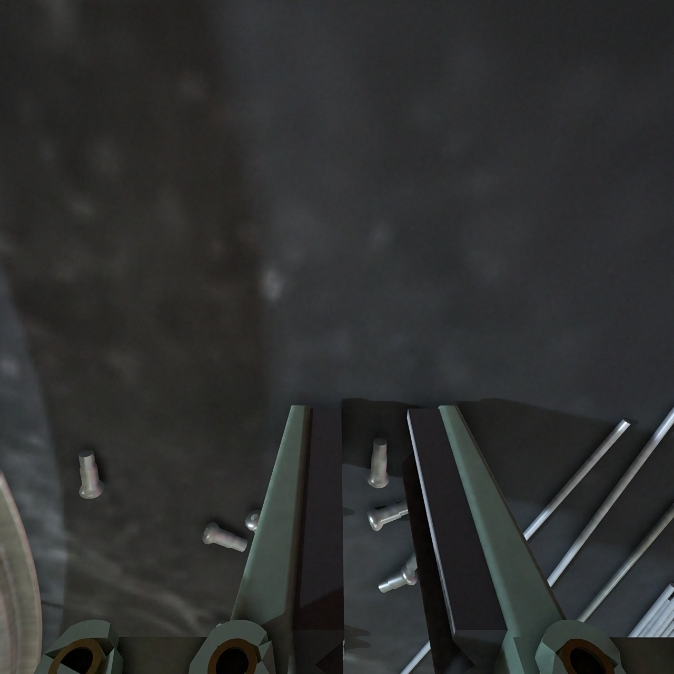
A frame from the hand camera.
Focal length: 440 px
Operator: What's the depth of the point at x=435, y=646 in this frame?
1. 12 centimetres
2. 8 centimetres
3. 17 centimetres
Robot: 2
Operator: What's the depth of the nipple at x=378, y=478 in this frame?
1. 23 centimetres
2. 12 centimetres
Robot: 2
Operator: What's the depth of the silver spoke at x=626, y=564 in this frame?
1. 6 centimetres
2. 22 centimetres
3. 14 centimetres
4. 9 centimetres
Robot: 3
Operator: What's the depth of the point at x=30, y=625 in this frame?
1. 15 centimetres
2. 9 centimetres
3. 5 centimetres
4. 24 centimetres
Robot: 1
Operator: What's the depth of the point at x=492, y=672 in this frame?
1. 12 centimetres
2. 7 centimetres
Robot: 2
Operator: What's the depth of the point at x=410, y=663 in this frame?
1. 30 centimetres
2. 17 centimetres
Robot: 2
